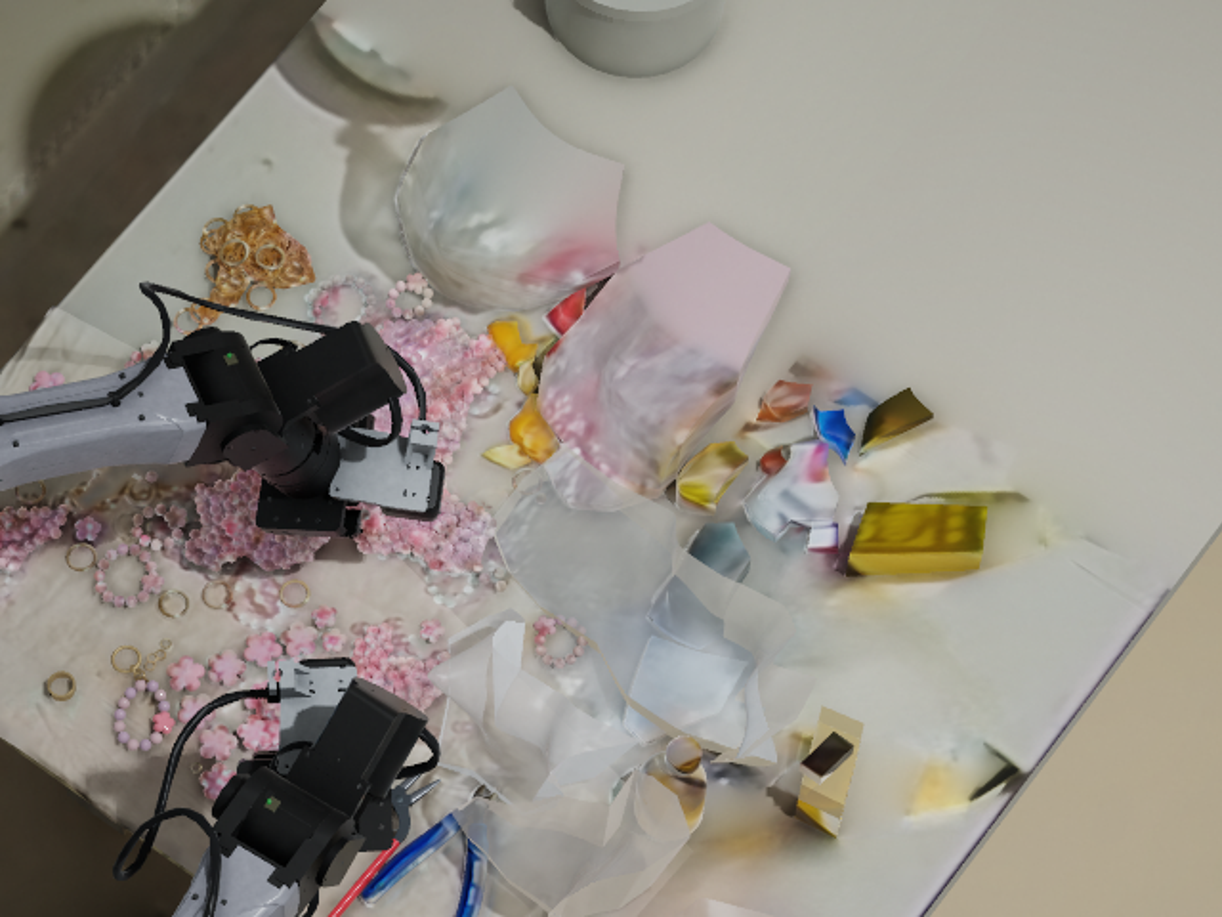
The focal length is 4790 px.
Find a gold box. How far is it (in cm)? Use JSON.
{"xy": [900, 541], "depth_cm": 352.2}
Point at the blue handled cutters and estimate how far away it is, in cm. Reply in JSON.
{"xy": [384, 883], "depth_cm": 341.1}
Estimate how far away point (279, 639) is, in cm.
349.0
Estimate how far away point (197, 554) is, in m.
3.509
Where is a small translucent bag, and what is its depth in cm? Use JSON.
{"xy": [480, 214], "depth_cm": 359.6}
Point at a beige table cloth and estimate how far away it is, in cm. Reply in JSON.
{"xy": [77, 747], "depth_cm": 345.1}
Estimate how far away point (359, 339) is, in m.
3.265
